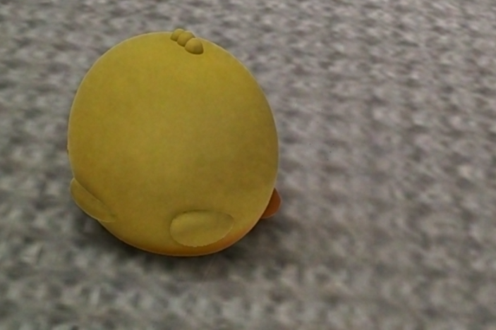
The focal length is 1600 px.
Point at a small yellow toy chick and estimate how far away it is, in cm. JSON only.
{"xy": [175, 149], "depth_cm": 24.5}
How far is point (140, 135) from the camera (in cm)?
24.5
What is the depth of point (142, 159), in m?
0.245
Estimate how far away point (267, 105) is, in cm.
25.9
